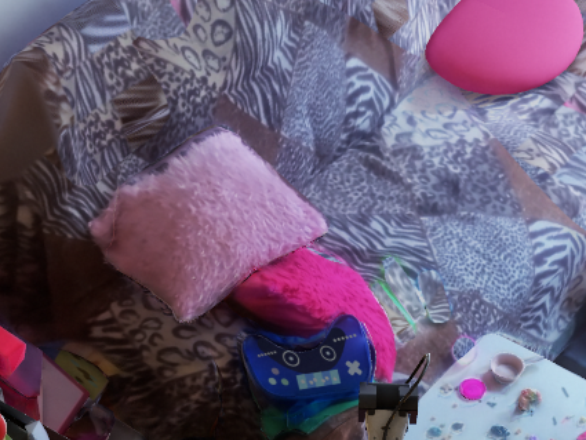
What's the camera's distance to the pale pink cushion near [200, 191], in m?
=> The picture puts the pale pink cushion near [200, 191] at a depth of 4.6 m.
What's the camera's distance to the blue game pad bag near [337, 384], in m?
=> The picture puts the blue game pad bag near [337, 384] at a depth of 4.5 m.
What's the camera's distance to point [299, 323], in m?
=> The picture puts point [299, 323] at a depth of 4.6 m.
What's the camera's distance to point [315, 272], in m?
=> The picture puts point [315, 272] at a depth of 4.7 m.
What's the camera's distance to point [174, 222], in m?
=> The picture puts point [174, 222] at a depth of 4.6 m.
What's the camera's distance to point [488, 3], in m?
=> The picture puts point [488, 3] at a depth of 5.3 m.
Camera-to-point [384, 381] range, in m?
=> From the viewpoint of this photo, point [384, 381] is 4.6 m away.
Give me the range from the camera to point [378, 389]. [m]
=> Point [378, 389] has a depth from the camera of 3.8 m.
